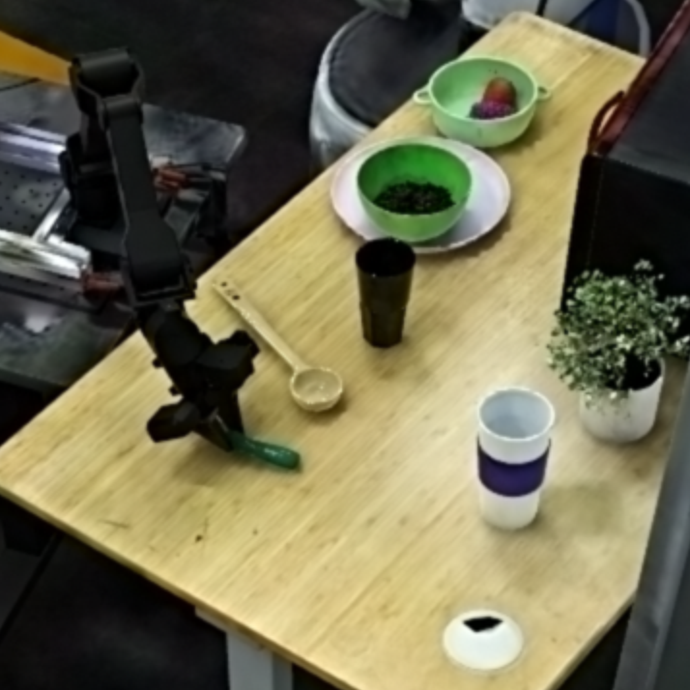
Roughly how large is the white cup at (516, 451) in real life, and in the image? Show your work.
True size ≈ 17.0 cm
Endpoints: (516, 388), (516, 527)
Size in the image = 527 - 388 = 139 px
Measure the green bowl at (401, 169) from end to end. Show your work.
True size ≈ 15.1 cm
Endpoints: (357, 192), (469, 192)
Size in the image = 469 - 357 = 112 px
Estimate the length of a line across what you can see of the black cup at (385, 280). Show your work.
True size ≈ 14.2 cm
Endpoints: (385, 237), (385, 347)
Size in the image = 347 - 237 = 110 px
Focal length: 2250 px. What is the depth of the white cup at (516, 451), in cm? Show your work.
Depth = focal length × true size / size in the image = 2250 × 17.0 / 139 = 275.2 cm
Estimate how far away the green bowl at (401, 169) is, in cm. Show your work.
Depth = focal length × true size / size in the image = 2250 × 15.1 / 112 = 303.3 cm
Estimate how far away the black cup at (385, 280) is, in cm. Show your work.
Depth = focal length × true size / size in the image = 2250 × 14.2 / 110 = 290.5 cm
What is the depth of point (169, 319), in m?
2.614
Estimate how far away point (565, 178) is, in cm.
313.7
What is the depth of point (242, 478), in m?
2.764
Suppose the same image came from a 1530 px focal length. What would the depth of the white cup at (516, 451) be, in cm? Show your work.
Depth = focal length × true size / size in the image = 1530 × 17.0 / 139 = 187.1 cm
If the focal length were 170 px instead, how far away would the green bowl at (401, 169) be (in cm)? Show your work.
Depth = focal length × true size / size in the image = 170 × 15.1 / 112 = 22.9 cm
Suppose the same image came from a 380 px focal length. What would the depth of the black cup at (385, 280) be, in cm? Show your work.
Depth = focal length × true size / size in the image = 380 × 14.2 / 110 = 49.1 cm
